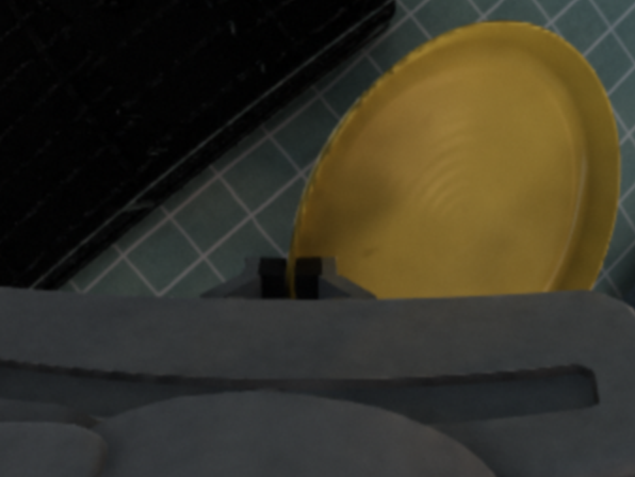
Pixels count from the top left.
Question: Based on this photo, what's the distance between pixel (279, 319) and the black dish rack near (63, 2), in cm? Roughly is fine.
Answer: 36

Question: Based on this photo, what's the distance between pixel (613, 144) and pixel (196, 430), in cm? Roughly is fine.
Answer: 25

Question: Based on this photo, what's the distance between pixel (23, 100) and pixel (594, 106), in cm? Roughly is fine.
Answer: 39

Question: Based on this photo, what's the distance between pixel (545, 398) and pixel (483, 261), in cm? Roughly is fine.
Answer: 15

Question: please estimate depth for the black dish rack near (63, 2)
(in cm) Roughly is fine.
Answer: 37

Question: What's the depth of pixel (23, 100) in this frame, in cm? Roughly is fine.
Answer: 38

